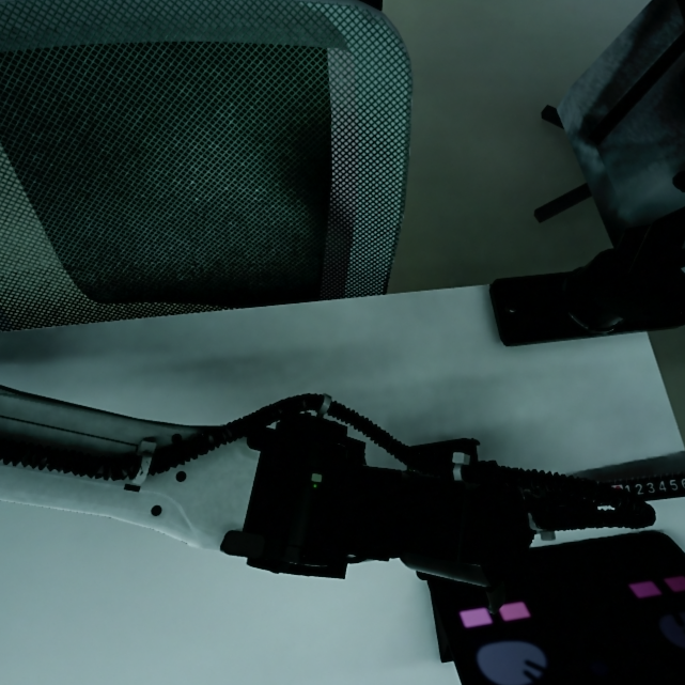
<question>Which of pixel 608,340 and the chair at 228,58 is at the greater distance from the camera?</question>
<answer>It would be pixel 608,340.</answer>
<question>Along the viewing direction, how far away is pixel 60,652 (centimetres)?</question>
<answer>45.3 cm from the camera.</answer>
<question>Tell me the distance between the camera and pixel 260,329. (Unit: centimetres)</question>
<answer>54.3 cm.</answer>
